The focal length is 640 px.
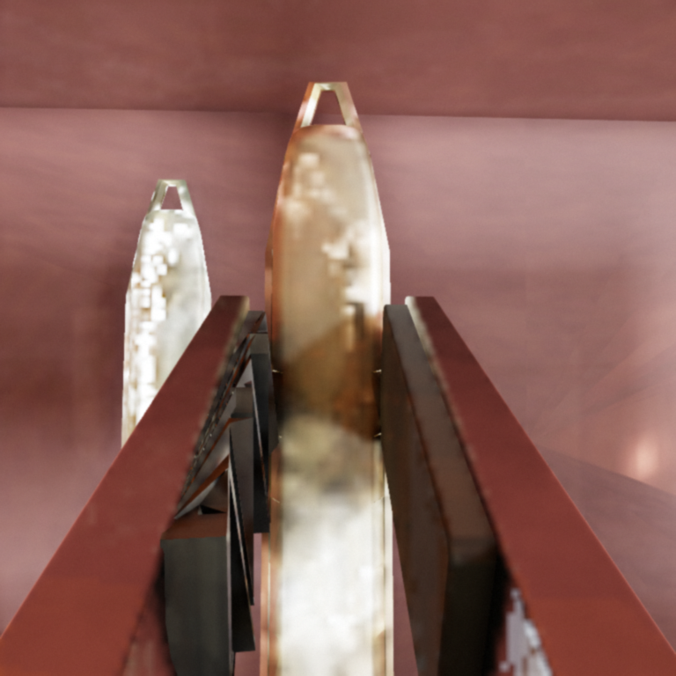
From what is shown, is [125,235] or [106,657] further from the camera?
[125,235]

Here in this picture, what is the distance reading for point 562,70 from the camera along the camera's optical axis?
0.122 m

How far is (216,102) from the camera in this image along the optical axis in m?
0.137

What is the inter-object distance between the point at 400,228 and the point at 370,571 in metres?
0.080

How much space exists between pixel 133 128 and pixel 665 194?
12.0cm

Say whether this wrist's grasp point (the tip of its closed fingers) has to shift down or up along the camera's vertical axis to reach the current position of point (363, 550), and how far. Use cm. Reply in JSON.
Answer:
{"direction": "down", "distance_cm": 2.4}

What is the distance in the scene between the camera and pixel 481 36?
0.363 feet

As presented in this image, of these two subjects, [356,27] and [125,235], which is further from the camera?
[125,235]

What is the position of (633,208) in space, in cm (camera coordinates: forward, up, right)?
(14.3, 2.9, 6.6)

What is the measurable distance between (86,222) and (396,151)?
70 mm

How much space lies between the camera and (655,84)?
12.7 cm

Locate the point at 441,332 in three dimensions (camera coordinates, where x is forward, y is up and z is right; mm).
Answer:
(72, 1, 12)

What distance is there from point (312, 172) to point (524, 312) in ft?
0.231

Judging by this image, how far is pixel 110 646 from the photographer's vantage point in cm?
3.2

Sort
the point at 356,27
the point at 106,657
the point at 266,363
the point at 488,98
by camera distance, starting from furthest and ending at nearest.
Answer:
1. the point at 488,98
2. the point at 356,27
3. the point at 266,363
4. the point at 106,657

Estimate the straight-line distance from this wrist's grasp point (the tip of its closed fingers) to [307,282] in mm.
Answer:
12

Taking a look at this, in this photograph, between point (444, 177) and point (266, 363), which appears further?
point (444, 177)

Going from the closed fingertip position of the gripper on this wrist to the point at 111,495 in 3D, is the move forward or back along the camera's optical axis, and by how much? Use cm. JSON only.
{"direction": "back", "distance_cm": 4.4}

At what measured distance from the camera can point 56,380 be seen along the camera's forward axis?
137mm

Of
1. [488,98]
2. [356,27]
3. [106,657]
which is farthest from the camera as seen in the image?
[488,98]

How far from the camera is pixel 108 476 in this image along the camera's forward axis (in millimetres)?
45

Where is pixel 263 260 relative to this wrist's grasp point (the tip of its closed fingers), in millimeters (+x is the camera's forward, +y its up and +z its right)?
(53, 21, -15)

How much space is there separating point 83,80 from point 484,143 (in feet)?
0.282

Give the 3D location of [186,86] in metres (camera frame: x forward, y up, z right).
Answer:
(0.130, 0.051, -0.031)

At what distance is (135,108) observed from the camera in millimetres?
140

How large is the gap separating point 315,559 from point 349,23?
86 millimetres

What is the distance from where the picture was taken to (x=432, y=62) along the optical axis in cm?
11.9
